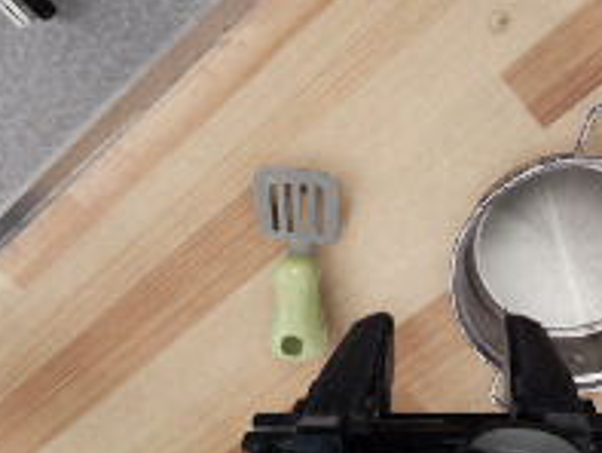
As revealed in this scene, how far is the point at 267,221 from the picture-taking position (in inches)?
9.22

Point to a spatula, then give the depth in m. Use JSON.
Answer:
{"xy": [301, 301], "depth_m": 0.231}

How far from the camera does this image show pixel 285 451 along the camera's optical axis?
14.4 centimetres

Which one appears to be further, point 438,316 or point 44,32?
point 44,32

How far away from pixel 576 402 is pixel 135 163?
196mm

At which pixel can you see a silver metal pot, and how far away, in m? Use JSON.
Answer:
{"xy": [600, 255], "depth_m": 0.197}

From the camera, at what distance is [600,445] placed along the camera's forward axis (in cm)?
11.7

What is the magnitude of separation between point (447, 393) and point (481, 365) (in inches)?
0.88

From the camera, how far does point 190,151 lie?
237mm

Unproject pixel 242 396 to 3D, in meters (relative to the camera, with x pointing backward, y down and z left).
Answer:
(-0.280, 0.080, 0.020)

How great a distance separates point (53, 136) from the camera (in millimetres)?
985

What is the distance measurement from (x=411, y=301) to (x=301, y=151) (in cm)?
8.2

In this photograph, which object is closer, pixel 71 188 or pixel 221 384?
pixel 71 188

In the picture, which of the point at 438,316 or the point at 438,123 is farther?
the point at 438,316

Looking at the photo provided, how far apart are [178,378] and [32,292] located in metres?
0.074

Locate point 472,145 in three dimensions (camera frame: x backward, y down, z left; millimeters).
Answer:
(-199, -33, -71)

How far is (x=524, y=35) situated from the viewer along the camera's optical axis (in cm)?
17.6

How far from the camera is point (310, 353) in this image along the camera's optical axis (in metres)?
0.237

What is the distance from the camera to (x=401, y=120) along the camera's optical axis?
204 millimetres
